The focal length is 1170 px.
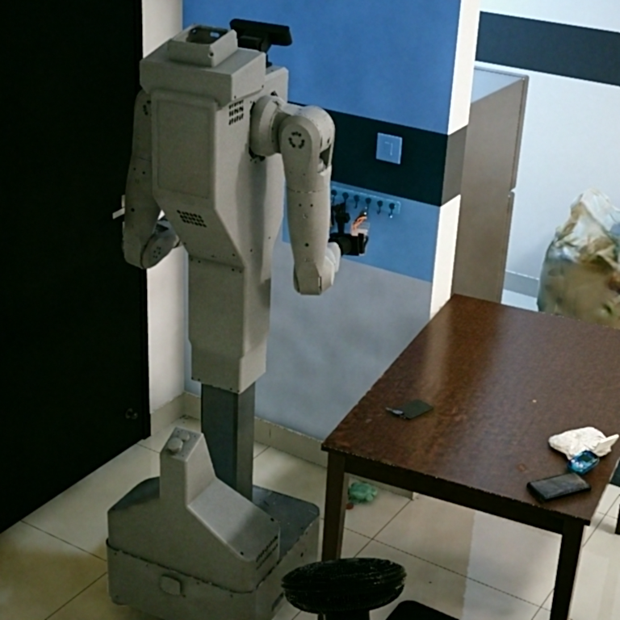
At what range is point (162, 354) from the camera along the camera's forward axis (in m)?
4.390

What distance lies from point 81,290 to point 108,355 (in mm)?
322

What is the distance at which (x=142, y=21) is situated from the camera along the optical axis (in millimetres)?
3779

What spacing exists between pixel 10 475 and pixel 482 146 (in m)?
1.917

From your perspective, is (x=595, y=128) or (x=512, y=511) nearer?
(x=512, y=511)

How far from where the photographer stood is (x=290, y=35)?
9.979ft

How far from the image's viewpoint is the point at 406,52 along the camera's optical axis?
140.01 inches

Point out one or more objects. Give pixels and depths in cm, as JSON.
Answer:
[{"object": "dark card holder", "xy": [407, 411], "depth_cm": 322.3}, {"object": "smartphone", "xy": [560, 489], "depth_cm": 289.2}, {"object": "green plush toy", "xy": [368, 492], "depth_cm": 412.4}]

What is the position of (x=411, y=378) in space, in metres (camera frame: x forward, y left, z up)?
(3.411, -0.297, -0.200)

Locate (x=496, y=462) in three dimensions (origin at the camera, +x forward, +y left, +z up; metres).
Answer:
(3.016, -0.484, -0.396)

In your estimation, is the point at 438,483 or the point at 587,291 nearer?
the point at 438,483

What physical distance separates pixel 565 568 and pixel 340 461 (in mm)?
632

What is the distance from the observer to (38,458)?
3.923m

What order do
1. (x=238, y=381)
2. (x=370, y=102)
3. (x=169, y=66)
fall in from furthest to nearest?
1. (x=370, y=102)
2. (x=238, y=381)
3. (x=169, y=66)

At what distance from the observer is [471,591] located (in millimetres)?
3698

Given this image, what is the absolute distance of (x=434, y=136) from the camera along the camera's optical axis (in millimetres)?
3605

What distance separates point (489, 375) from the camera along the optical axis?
3446 mm

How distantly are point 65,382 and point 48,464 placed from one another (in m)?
0.293
